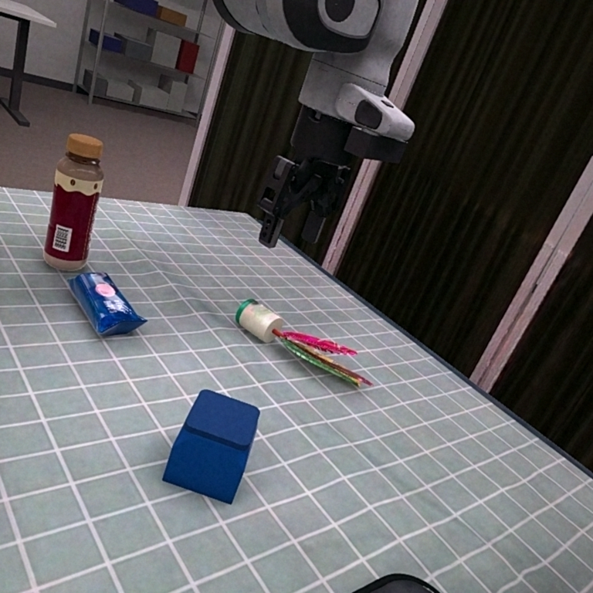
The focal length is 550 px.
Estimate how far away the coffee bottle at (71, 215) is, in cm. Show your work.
True size ~ 14.9 cm
Edge pixels: (61, 269), (83, 156)
Apparent size = sqrt((83 - 61)**2 + (269 - 156)**2) = 115 px
Depth = focal length * true size / apparent size = 550 * 14.9 / 115 = 71.3 cm
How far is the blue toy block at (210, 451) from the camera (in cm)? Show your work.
True size ~ 8.3 cm
Edge pixels: (196, 492), (230, 397)
Apparent size = sqrt((230 - 196)**2 + (492 - 397)**2) = 101 px
Depth = focal length * true size / apparent size = 550 * 8.3 / 101 = 45.2 cm
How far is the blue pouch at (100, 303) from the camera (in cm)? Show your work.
True size ~ 4.8 cm
Edge pixels: (86, 314), (120, 291)
Apparent size = sqrt((120 - 86)**2 + (314 - 291)**2) = 41 px
Depth = focal length * true size / apparent size = 550 * 4.8 / 41 = 64.4 cm
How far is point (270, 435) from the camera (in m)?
0.56
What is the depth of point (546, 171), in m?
1.05
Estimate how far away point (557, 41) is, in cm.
101.8
